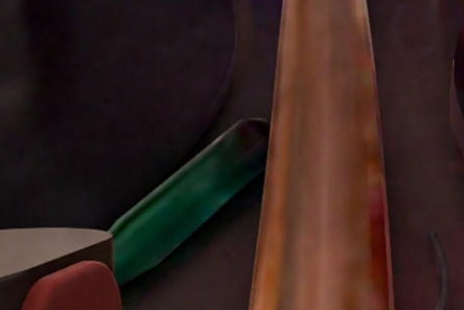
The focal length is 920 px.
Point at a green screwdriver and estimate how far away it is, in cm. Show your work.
Pixel: (207, 169)
Edges: (170, 176), (206, 220)
Apparent size = √((206 - 170)² + (220 - 176)²) = 57 px
True size ≈ 1.3 cm
Distance from the camera = focal length · true size / apparent size = 920 · 1.3 / 57 = 21.0 cm
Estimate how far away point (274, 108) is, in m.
0.210
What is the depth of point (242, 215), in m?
0.223
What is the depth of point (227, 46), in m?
0.248
